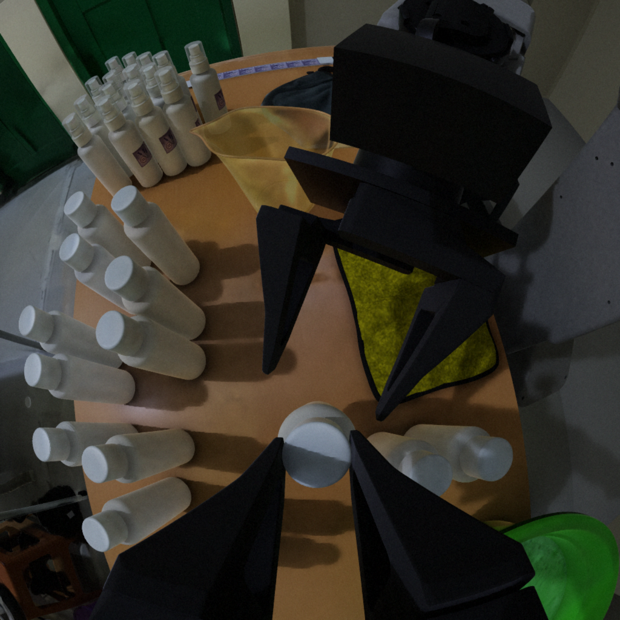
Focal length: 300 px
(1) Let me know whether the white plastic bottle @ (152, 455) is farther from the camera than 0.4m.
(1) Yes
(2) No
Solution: 2
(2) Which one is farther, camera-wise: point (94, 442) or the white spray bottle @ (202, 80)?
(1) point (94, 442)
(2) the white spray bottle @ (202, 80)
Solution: 2
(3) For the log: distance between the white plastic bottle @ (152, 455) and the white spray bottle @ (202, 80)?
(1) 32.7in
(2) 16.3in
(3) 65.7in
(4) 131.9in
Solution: 2
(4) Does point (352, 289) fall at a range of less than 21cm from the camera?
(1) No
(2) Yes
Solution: 1
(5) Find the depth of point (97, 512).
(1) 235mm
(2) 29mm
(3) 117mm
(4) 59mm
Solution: 1
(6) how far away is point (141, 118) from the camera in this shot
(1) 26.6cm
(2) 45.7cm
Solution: 1
